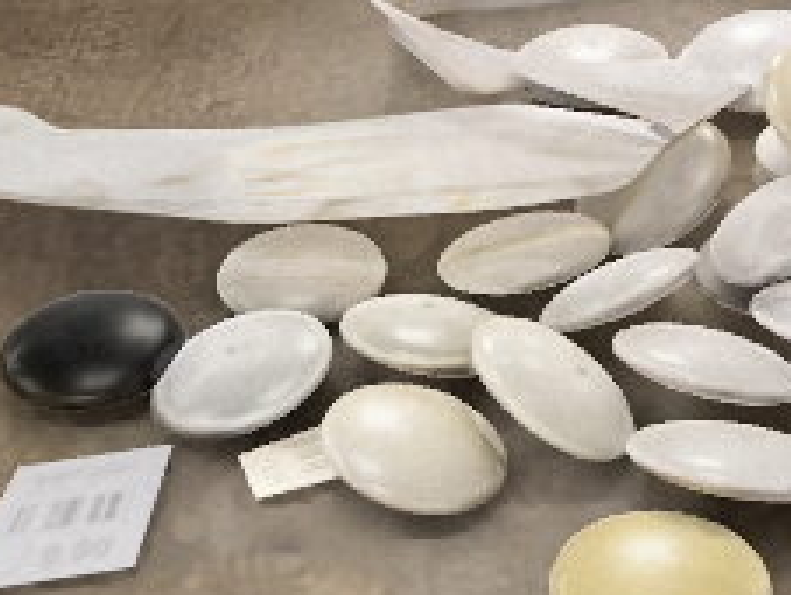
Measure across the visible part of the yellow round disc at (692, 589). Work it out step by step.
Physical size ≈ 4.2 cm
Edges: (550, 589), (773, 589)
Size in the image = 773 − 550 = 223 px
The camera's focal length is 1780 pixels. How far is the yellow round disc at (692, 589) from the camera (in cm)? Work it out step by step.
Distance from the camera = focal length × physical size / size in the image = 1780 × 4.2 / 223 = 33.5 cm
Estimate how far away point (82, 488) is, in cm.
39.2
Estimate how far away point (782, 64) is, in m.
0.419
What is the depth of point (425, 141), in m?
0.460
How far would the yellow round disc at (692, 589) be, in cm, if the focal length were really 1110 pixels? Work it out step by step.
Distance from the camera = focal length × physical size / size in the image = 1110 × 4.2 / 223 = 20.9 cm
